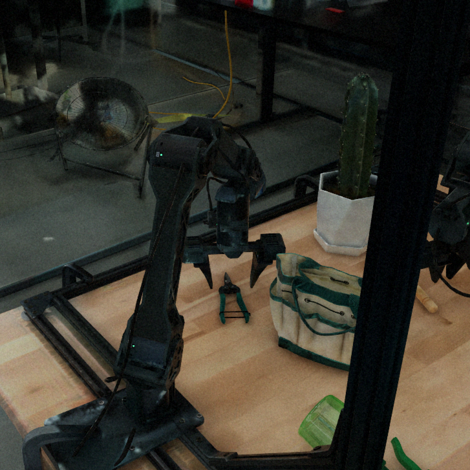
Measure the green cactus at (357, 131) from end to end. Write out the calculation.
Physical size ≈ 25.0 cm
Edge pixels: (352, 197), (363, 73)
Size in the image = √((363 − 352)² + (197 − 73)²) = 124 px
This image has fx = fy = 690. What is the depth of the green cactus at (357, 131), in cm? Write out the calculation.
Distance from the camera = focal length × physical size ÷ size in the image = 690 × 25.0 ÷ 124 = 139.1 cm
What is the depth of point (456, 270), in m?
1.26
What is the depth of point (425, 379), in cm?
112.5
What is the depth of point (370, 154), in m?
1.36
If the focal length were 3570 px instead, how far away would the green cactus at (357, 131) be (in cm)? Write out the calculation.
Distance from the camera = focal length × physical size ÷ size in the image = 3570 × 25.0 ÷ 124 = 719.8 cm
